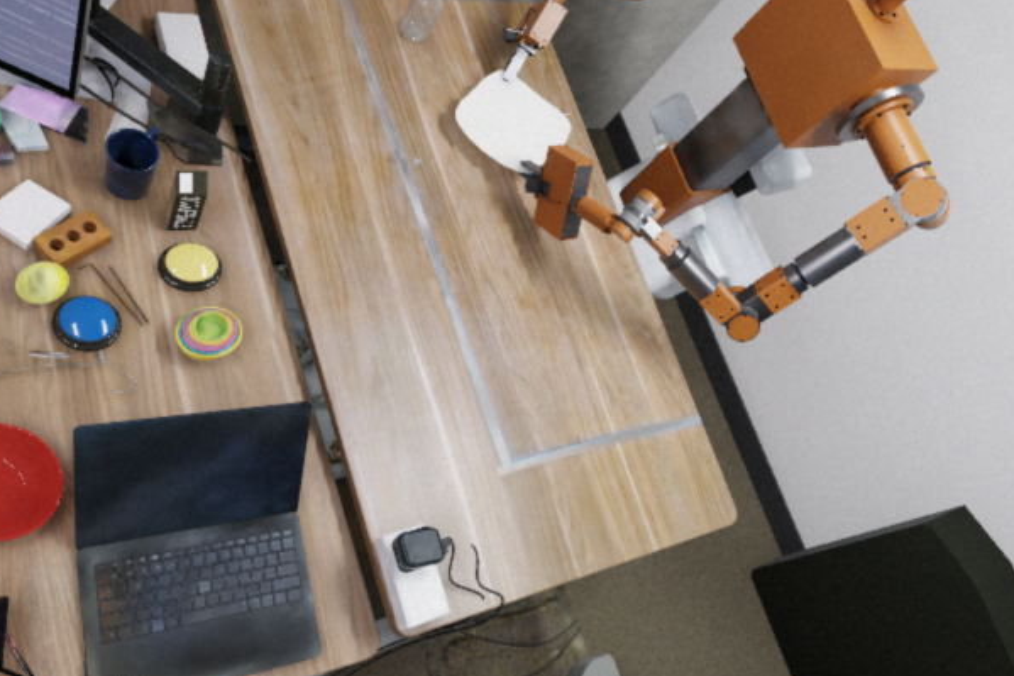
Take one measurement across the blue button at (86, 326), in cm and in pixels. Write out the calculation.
True size ≈ 8.4 cm
Edges: (86, 296), (86, 351)
Apparent size = 351 − 296 = 55 px
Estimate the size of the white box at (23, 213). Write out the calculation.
True size ≈ 9.7 cm
Edges: (1, 234), (48, 191)
Apparent size = √((48 − 1)² + (234 − 191)²) = 64 px
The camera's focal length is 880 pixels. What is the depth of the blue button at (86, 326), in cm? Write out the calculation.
Depth = focal length × true size / apparent size = 880 × 8.4 / 55 = 134.4 cm
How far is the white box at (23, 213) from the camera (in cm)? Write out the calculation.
Depth = focal length × true size / apparent size = 880 × 9.7 / 64 = 133.4 cm
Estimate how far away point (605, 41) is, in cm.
275.8
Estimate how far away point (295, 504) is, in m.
1.374
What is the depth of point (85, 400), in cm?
131.1
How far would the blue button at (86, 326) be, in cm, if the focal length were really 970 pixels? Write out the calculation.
Depth = focal length × true size / apparent size = 970 × 8.4 / 55 = 148.1 cm
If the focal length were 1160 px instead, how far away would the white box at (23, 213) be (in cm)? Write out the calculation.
Depth = focal length × true size / apparent size = 1160 × 9.7 / 64 = 175.8 cm
